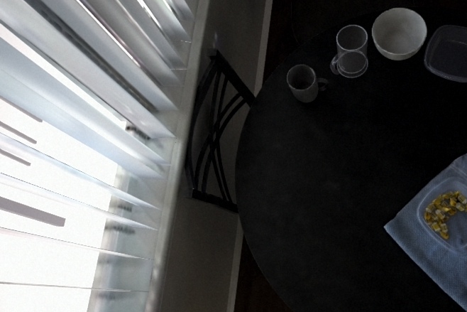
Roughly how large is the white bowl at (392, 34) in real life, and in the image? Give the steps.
Actual span ≈ 16.3 cm
Opposite edges: (375, 45), (424, 21)
Span in the image = √((424 - 375)² + (45 - 21)²) = 55 px
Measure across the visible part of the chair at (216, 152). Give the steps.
Actual span ≈ 44.8 cm
Opposite edges: (209, 204), (229, 64)
Span in the image = √((229 - 209)² + (204 - 64)²) = 141 px
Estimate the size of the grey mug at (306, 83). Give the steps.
Actual span ≈ 11.3 cm
Opposite edges: (291, 68), (317, 94)
Span in the image = √((317 - 291)² + (94 - 68)²) = 37 px
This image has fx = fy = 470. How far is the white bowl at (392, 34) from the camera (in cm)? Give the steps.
Distance = focal length · actual span / span in the image = 470 · 16.3 / 55 = 139.3 cm
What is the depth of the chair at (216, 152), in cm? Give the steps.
Distance = focal length · actual span / span in the image = 470 · 44.8 / 141 = 149.3 cm
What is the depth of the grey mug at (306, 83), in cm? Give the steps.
Distance = focal length · actual span / span in the image = 470 · 11.3 / 37 = 143.5 cm
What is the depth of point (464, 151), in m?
1.327
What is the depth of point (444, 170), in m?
1.316
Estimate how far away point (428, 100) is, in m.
1.397
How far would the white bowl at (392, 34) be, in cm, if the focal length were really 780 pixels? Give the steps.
Distance = focal length · actual span / span in the image = 780 · 16.3 / 55 = 231.2 cm
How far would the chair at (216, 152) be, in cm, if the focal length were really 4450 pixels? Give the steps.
Distance = focal length · actual span / span in the image = 4450 · 44.8 / 141 = 1413.9 cm
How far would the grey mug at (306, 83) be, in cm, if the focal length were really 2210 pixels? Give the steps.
Distance = focal length · actual span / span in the image = 2210 · 11.3 / 37 = 674.9 cm
